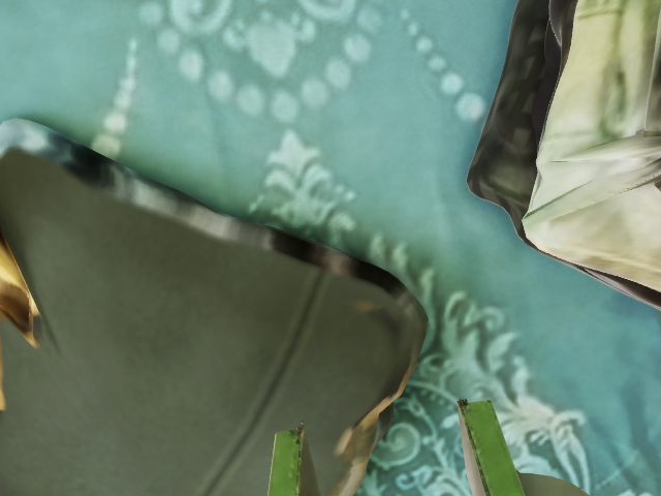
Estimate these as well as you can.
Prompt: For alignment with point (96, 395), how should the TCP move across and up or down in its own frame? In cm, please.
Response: 15.1 cm left, 10.8 cm down.

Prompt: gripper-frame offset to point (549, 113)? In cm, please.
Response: 7.8 cm right, 6.2 cm up, 14.4 cm forward.

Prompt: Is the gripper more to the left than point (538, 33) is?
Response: Yes.

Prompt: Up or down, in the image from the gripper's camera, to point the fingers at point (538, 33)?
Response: Up.

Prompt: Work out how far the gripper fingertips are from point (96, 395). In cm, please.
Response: ~26.8 cm.

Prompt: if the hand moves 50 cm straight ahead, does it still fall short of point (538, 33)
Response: No.

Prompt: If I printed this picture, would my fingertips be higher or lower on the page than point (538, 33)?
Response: Lower.

